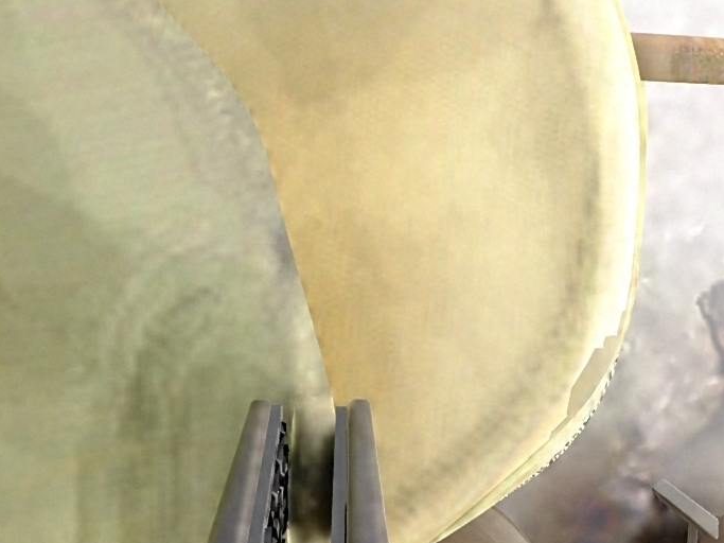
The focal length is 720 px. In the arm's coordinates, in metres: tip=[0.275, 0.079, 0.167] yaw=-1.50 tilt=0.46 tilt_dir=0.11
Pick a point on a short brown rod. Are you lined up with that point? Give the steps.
Short brown rod: pixel (667, 48)
Where the gripper would land: (341, 364)
Offset right in the picture ≈ 0.155 m
Offset up in the picture ≈ 0.147 m
Picture right, in the arm's axes = (cos(yaw), sin(yaw)) = (cos(-1.50), sin(-1.50)) = (0.071, -0.997)
Picture up, in the arm's axes = (-sin(yaw), cos(yaw)) = (0.997, 0.071)
Move = offset right · picture right + offset up · picture up = 0.155 · (0.071, -0.997) + 0.147 · (0.997, 0.071) = (0.158, -0.144) m
Goal = tip + move = (0.275, 0.079) + (0.158, -0.144) = (0.433, -0.065) m
Distance to move = √(0.158² + (-0.144)²) = 0.214 m
Lined up (within 0.02 m)? 0.214 ≥ 0.02, so no
